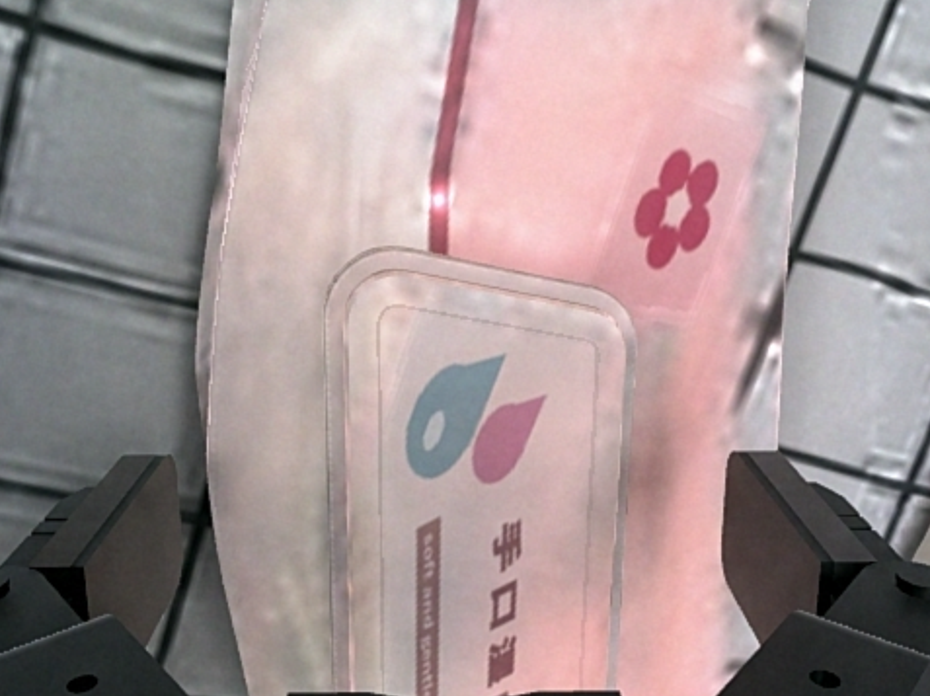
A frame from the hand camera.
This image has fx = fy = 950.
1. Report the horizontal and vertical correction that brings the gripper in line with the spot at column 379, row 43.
1.1 cm left, 7.1 cm up
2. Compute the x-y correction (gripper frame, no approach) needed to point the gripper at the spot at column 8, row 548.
8.0 cm left, 1.7 cm down
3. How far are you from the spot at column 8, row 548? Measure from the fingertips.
approximately 8.3 cm
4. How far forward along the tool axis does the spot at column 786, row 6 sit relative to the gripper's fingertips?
approximately 2.4 cm
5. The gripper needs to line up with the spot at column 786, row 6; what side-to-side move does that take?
5.6 cm right
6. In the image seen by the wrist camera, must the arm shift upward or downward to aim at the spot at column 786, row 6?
up
